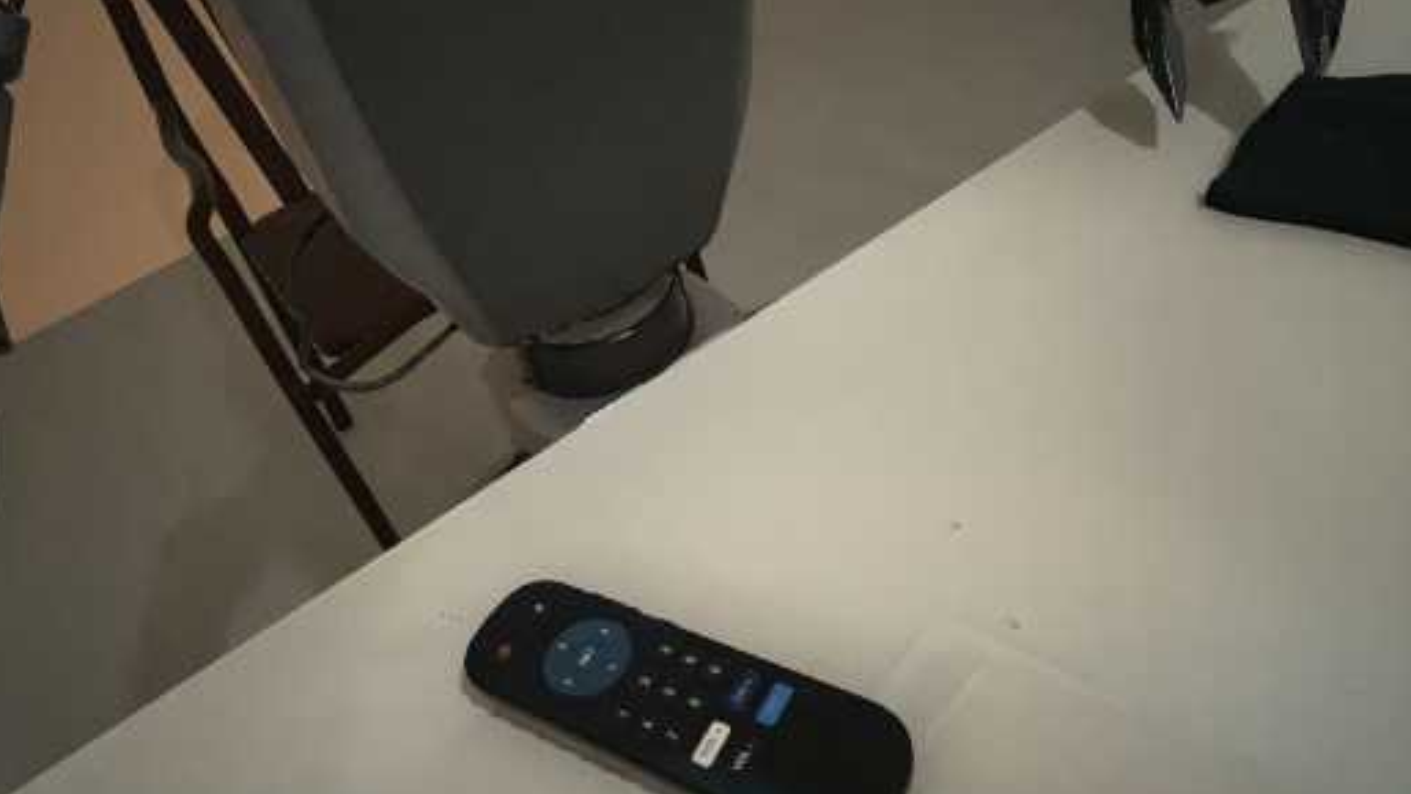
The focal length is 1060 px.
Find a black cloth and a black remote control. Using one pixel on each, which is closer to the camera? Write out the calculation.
Black cloth: pixel (1404, 185), depth ≈ 39.5 cm
Black remote control: pixel (734, 745), depth ≈ 27.8 cm
Compare the depths: 27.8 < 39.5
Closer: black remote control
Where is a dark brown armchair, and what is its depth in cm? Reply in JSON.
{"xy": [190, 34], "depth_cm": 144.1}
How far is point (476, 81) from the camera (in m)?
0.353
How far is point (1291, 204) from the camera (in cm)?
40.7
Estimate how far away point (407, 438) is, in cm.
177.3
